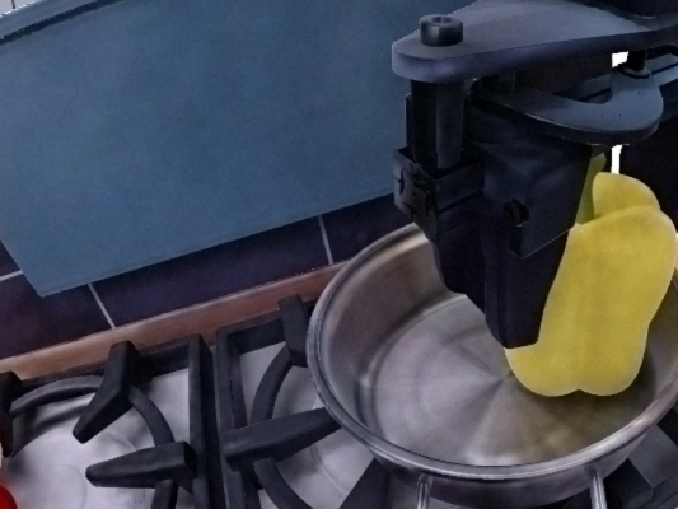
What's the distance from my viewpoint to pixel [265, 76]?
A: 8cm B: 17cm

B

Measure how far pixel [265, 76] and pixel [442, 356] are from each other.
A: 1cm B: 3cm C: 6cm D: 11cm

D

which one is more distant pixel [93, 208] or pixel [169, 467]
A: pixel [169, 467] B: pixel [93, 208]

B

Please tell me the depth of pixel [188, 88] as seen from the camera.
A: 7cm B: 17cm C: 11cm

B

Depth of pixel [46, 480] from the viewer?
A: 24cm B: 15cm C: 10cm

B

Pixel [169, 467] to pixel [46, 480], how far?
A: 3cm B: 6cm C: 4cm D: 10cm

B

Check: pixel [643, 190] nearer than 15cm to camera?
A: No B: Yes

B

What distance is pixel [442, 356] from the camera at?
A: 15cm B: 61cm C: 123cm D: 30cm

A

